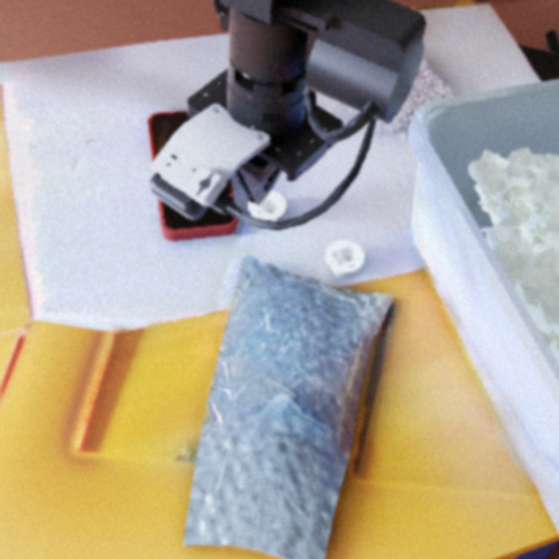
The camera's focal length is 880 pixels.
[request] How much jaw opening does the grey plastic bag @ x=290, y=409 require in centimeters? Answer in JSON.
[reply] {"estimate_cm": 10.8}
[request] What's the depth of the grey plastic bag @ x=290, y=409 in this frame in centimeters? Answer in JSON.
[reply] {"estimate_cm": 62.9}
